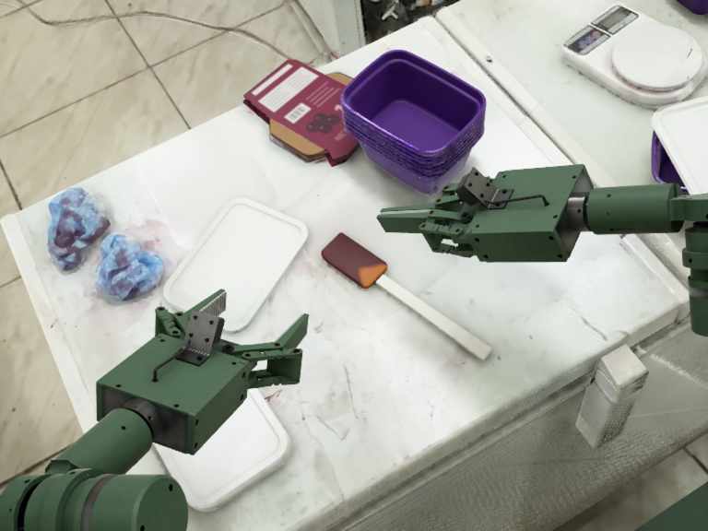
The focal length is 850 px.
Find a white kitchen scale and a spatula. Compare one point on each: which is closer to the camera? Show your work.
White kitchen scale: pixel (608, 49), depth ≈ 119.6 cm
Spatula: pixel (365, 268), depth ≈ 106.6 cm
Depths: 106.6 < 119.6
Closer: spatula
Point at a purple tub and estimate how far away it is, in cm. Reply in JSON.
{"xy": [421, 87], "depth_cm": 112.0}
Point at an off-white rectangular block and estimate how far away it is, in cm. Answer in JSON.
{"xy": [624, 383], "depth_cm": 97.0}
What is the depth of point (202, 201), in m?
1.162
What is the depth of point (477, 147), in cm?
116.1
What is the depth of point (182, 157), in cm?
120.8
